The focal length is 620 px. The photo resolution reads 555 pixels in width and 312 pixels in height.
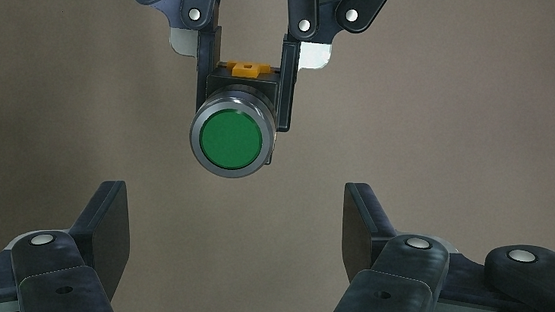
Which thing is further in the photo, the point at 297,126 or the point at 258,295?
the point at 297,126

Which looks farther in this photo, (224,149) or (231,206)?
(231,206)

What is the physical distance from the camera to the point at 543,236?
36.8cm

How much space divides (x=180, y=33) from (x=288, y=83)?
47 mm

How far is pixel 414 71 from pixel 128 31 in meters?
0.199

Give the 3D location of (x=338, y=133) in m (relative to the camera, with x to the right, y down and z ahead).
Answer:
(0.039, -0.015, 0.395)

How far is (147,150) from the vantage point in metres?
0.382

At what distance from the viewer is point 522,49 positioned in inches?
17.09

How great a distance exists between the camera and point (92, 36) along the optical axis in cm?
42.3

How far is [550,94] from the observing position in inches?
16.41

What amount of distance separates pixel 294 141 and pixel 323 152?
0.066ft

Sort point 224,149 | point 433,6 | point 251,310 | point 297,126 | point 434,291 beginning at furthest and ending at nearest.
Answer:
point 433,6 > point 297,126 > point 251,310 > point 224,149 > point 434,291

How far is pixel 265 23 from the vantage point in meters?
0.435

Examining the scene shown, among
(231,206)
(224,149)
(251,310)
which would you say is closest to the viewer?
(224,149)

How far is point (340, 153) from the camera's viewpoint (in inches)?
15.26

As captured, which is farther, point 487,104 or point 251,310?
point 487,104

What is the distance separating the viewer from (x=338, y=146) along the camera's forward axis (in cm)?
39.0

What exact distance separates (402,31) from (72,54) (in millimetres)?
229

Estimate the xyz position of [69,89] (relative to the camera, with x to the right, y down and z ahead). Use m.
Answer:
(-0.138, -0.044, 0.401)

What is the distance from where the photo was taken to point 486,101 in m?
0.412

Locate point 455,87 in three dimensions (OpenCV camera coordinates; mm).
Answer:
(118, -45, 416)

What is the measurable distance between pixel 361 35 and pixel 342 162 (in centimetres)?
10.3

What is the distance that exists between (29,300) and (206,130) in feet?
0.429
